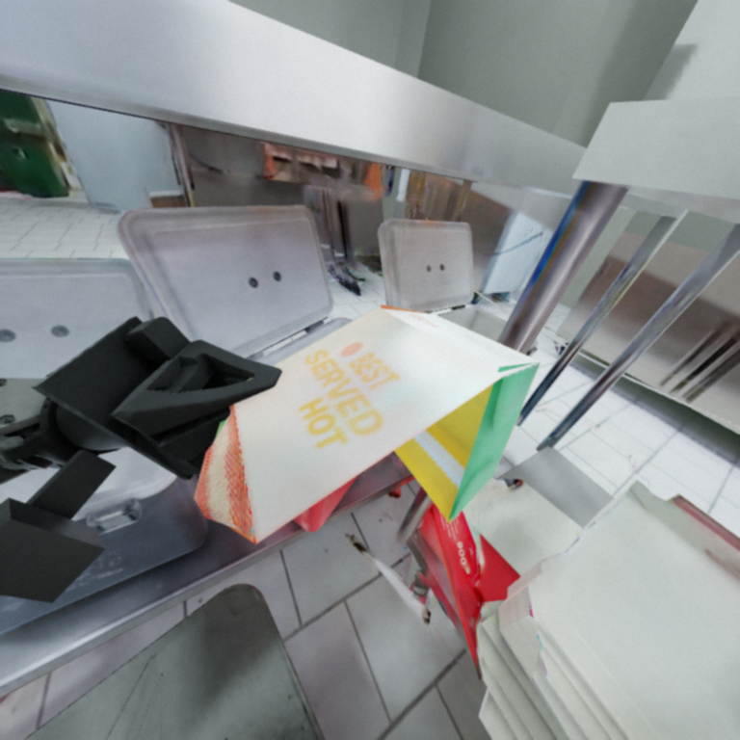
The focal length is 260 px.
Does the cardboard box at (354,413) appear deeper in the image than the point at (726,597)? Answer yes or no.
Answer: no
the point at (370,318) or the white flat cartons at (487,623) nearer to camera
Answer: the point at (370,318)
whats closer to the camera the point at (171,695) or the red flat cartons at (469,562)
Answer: the point at (171,695)
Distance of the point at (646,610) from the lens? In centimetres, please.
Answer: 33.3 cm
